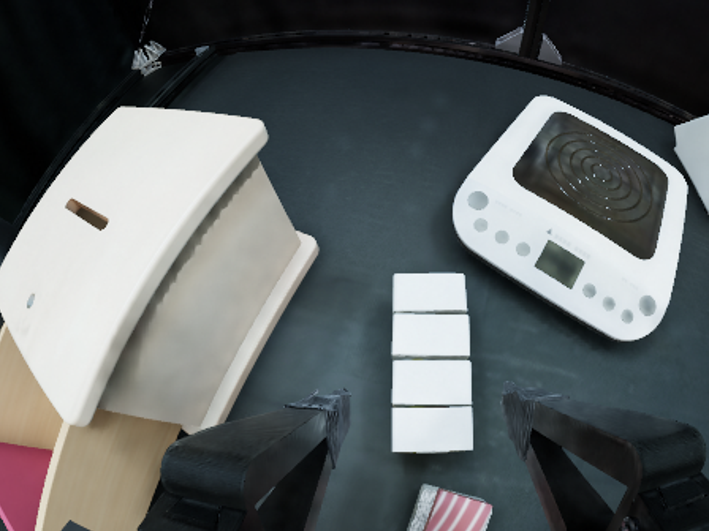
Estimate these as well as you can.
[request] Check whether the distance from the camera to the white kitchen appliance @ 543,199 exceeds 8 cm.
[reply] yep
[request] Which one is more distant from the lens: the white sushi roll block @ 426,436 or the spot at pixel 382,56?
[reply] the spot at pixel 382,56
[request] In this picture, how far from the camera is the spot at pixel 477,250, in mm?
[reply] 197 mm
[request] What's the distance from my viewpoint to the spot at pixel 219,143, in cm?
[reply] 14.2 cm
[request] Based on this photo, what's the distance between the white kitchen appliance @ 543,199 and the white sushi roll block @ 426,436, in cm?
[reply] 15.8 cm
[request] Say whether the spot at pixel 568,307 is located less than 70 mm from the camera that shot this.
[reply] nope
